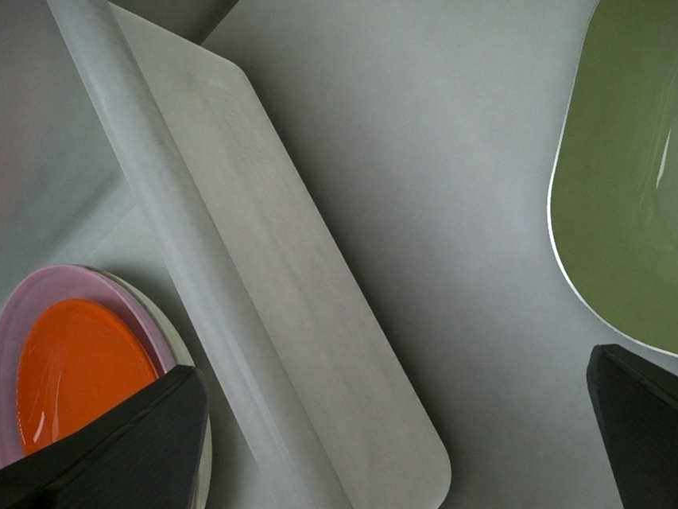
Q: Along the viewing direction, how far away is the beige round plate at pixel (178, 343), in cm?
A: 39.5 centimetres
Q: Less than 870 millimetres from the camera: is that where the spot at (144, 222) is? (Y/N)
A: Y
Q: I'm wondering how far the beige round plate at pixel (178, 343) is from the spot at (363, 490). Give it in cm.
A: 17.2 centimetres
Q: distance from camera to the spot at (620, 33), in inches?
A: 9.9 inches
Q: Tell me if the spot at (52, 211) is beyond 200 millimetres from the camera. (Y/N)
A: Y
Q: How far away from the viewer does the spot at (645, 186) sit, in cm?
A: 26.8 centimetres
